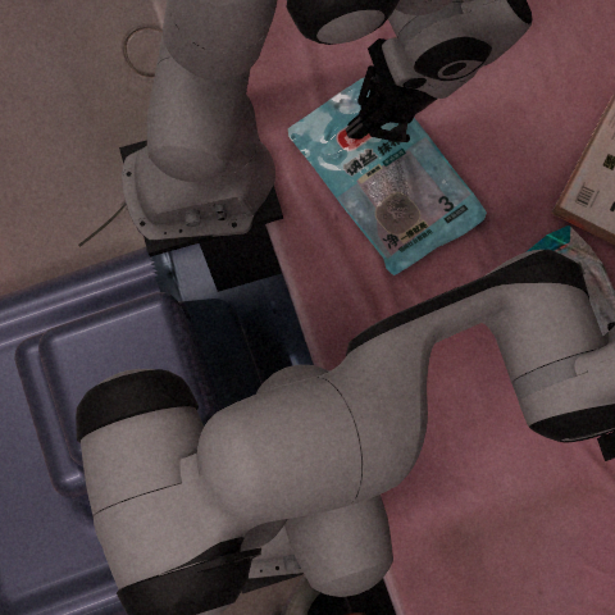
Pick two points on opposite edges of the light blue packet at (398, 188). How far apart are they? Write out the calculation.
Real size ≈ 28.2 cm
Edge pixels: (331, 98), (440, 245)
Size in the image = sqrt((440 - 331)^2 + (245 - 98)^2) = 183 px
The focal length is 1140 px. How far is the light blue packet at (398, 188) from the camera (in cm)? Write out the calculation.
Distance from the camera = focal length * real size / size in the image = 1140 * 28.2 / 183 = 175.7 cm
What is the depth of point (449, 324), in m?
1.01
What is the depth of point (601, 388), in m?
1.02
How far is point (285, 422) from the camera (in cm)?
88.5
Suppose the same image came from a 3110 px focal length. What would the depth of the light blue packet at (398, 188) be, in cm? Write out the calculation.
Distance from the camera = focal length * real size / size in the image = 3110 * 28.2 / 183 = 479.2 cm
